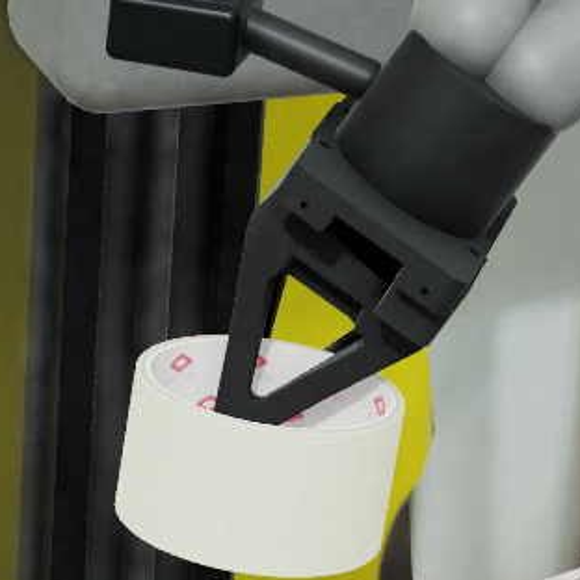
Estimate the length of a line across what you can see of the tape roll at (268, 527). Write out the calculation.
Physical span ≈ 8.4 cm
Edges: (124, 435), (391, 481)
Span in the image = √((391 − 124)² + (481 − 435)²) = 271 px
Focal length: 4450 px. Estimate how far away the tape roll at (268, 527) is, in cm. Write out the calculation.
Depth = focal length × physical span / span in the image = 4450 × 8.4 / 271 = 137.9 cm
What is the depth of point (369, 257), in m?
1.389
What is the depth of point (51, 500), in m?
1.910
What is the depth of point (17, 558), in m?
1.935
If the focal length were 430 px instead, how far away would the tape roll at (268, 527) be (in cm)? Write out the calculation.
Depth = focal length × physical span / span in the image = 430 × 8.4 / 271 = 13.3 cm
